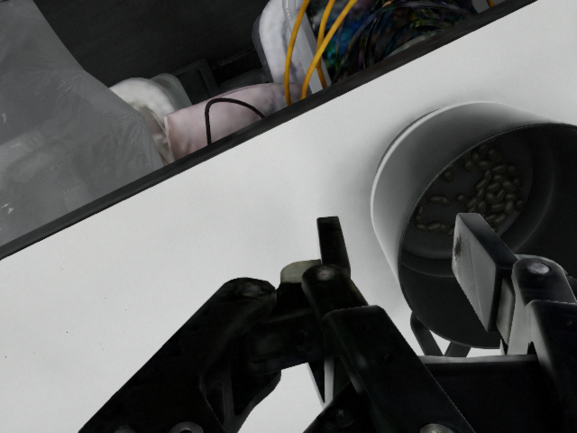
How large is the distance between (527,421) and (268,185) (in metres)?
0.248

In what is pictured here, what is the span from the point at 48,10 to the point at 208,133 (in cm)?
76.6

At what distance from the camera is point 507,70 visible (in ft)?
0.993

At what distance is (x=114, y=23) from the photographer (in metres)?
1.069

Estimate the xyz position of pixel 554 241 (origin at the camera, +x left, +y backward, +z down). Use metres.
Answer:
(-0.165, -0.310, 0.015)

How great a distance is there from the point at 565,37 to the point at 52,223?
13.59 inches

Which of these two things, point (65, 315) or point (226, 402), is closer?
point (226, 402)

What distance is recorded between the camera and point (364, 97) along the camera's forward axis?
30.1cm

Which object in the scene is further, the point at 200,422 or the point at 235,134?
the point at 235,134

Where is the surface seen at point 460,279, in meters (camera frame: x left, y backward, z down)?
(-0.055, -0.160, 0.020)

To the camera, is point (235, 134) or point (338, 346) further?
point (235, 134)

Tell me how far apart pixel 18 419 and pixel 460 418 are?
399 millimetres

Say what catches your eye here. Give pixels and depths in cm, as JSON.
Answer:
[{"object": "dried beans", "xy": [511, 196], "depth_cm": 32.6}]

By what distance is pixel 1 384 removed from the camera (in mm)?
362

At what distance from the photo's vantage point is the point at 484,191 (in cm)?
32.5

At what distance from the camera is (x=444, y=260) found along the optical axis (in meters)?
0.345

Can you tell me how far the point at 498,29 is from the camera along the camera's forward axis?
0.292 meters

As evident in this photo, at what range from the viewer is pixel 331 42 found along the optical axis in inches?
23.47
